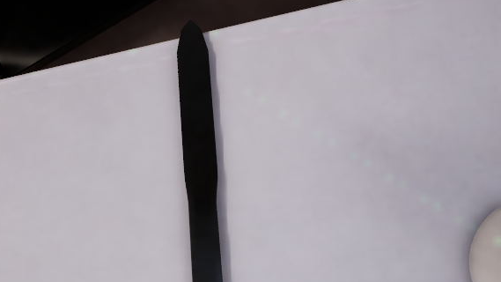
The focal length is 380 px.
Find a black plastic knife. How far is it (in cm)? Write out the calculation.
Position in the image: (201, 113)
Opposite edges: (184, 176), (217, 174)
Span in pixels = √((217 − 184)² + (176 − 174)²) = 33 px
Actual span ≈ 1.6 cm
Depth = focal length × actual span / span in pixels = 380 × 1.6 / 33 = 18.4 cm
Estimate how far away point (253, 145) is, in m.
0.193
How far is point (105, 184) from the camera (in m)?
0.196
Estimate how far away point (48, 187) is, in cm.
19.6
